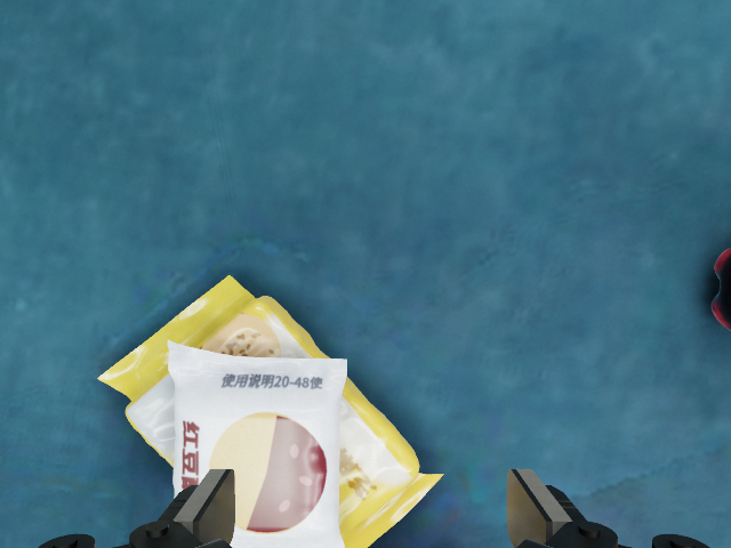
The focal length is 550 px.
- which nearer pixel (207, 526) or pixel (249, 534): pixel (207, 526)
- pixel (295, 457) distance from viewpoint: 24 cm
- pixel (371, 540) distance from lens: 29 cm
- pixel (222, 284) z distance from camera: 28 cm
- pixel (288, 468) z distance from camera: 24 cm
- pixel (274, 459) depth: 24 cm
